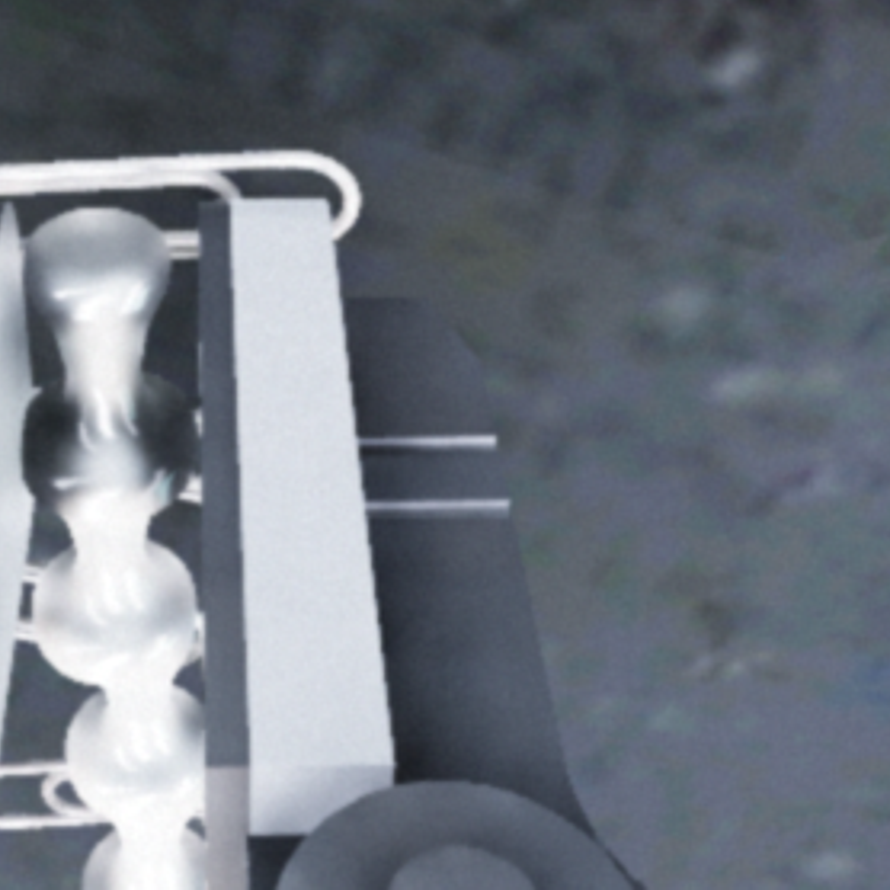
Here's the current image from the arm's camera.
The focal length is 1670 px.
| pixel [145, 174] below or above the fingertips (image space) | above |
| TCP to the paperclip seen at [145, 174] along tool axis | 0.01 meters |
